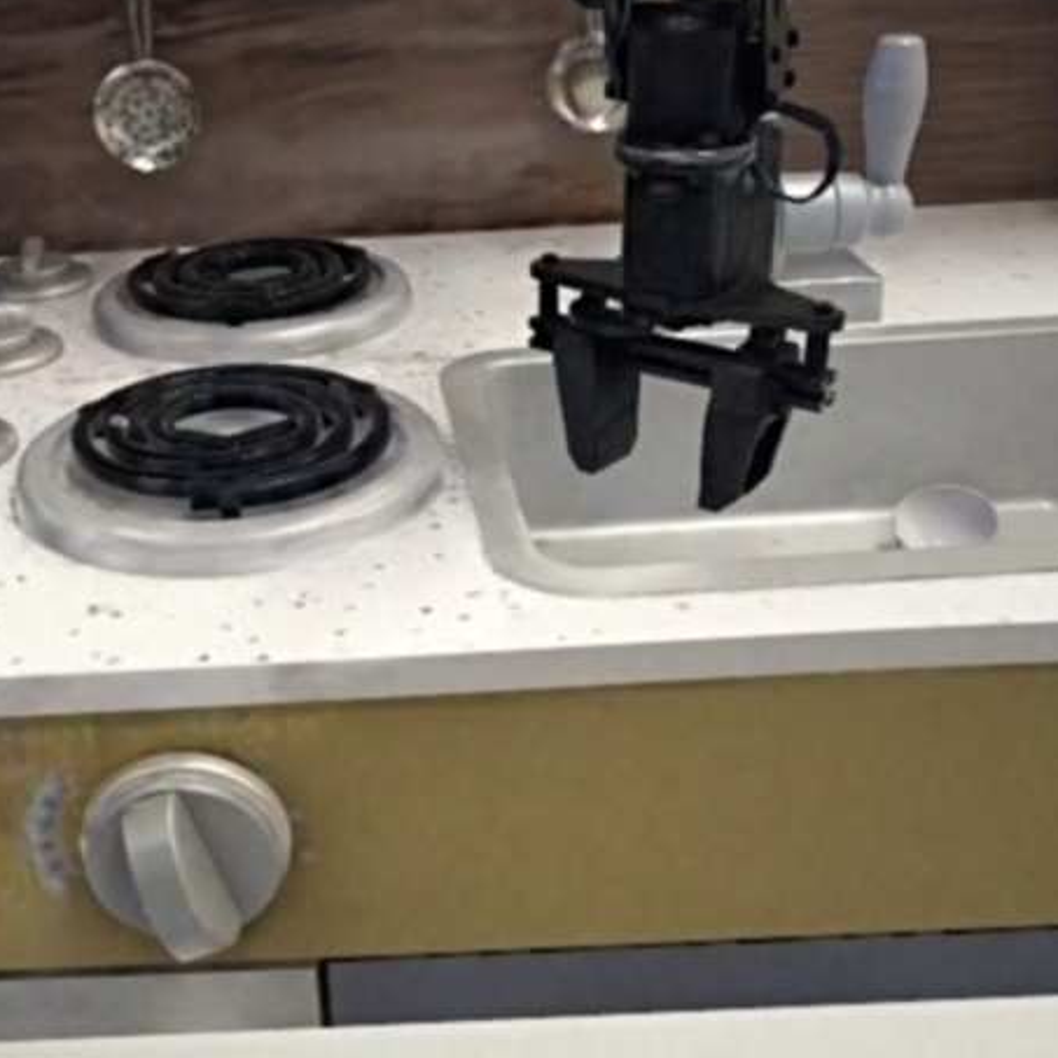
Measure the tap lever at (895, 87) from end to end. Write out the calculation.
Actual size ~ 5.5 cm
Edges: (895, 35), (895, 183)
Apparent size = 183 - 35 = 148 px
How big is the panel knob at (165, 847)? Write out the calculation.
Actual size ~ 5.0 cm
Edges: (105, 807), (260, 910)
Apparent size = sqrt((260 - 105)**2 + (910 - 807)**2) = 186 px
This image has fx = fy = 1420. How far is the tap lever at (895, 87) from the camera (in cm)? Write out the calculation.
Distance = focal length * actual size / apparent size = 1420 * 5.5 / 148 = 52.8 cm
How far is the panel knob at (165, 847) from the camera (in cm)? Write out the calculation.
Distance = focal length * actual size / apparent size = 1420 * 5.0 / 186 = 38.2 cm
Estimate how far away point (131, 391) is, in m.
0.474
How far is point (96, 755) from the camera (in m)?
0.365
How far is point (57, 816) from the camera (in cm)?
37.4
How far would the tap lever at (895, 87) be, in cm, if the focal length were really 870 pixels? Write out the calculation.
Distance = focal length * actual size / apparent size = 870 * 5.5 / 148 = 32.3 cm
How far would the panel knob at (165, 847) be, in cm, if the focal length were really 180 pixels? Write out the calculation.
Distance = focal length * actual size / apparent size = 180 * 5.0 / 186 = 4.8 cm
